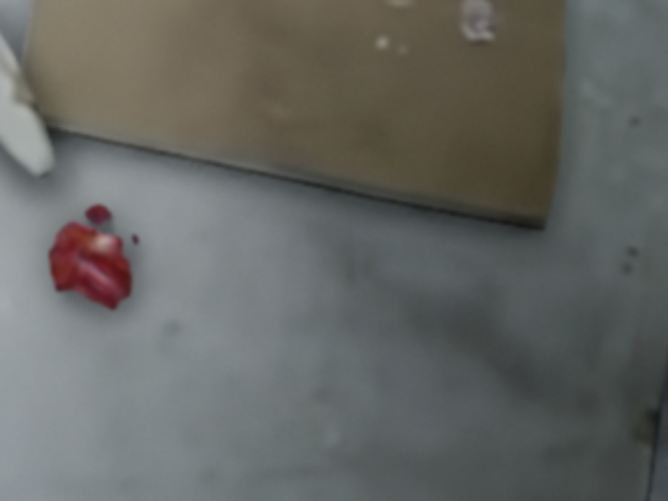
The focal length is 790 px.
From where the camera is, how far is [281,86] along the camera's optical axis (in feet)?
0.70

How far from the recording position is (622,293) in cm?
24.2

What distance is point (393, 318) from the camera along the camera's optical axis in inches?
8.44

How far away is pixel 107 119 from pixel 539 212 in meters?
0.12

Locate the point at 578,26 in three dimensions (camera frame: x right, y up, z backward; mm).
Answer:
(70, 66, -259)

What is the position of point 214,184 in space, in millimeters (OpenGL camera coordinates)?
(-32, 17, -205)

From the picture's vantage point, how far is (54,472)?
0.17 meters

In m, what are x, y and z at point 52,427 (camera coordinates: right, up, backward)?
(-0.066, -0.042, -0.175)

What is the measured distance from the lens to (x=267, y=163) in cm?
20.7

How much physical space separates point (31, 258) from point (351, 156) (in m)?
0.09

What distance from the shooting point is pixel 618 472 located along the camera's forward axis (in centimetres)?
22.8

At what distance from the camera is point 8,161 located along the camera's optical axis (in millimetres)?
186

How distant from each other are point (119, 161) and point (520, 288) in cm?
11.5

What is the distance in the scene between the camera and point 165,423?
0.19m

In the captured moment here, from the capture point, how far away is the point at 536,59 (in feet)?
0.81
